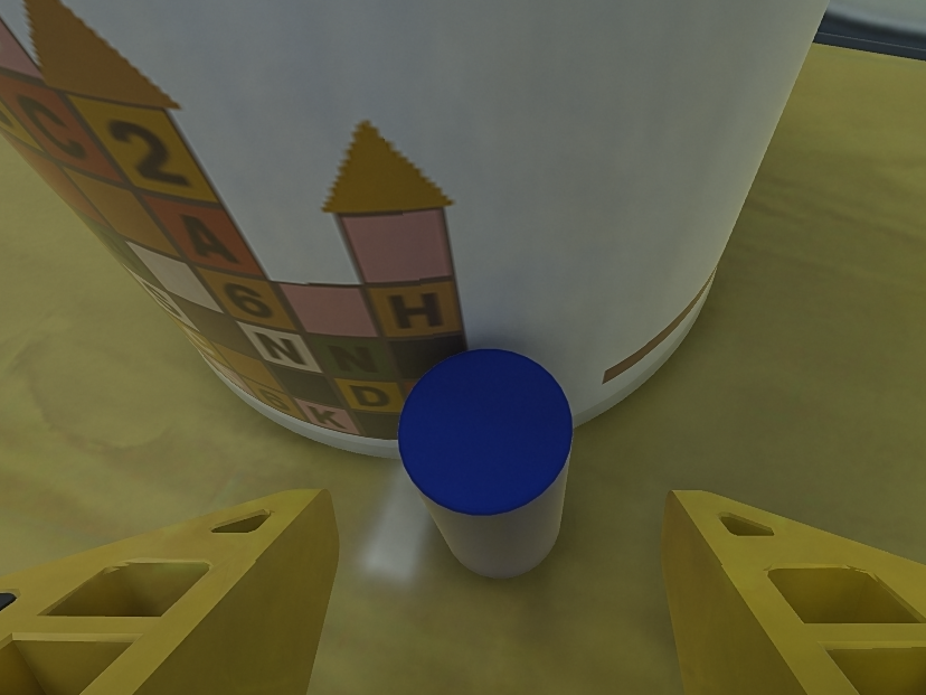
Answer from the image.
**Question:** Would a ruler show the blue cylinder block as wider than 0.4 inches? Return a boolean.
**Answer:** true

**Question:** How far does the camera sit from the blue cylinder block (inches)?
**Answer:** 3.8 inches

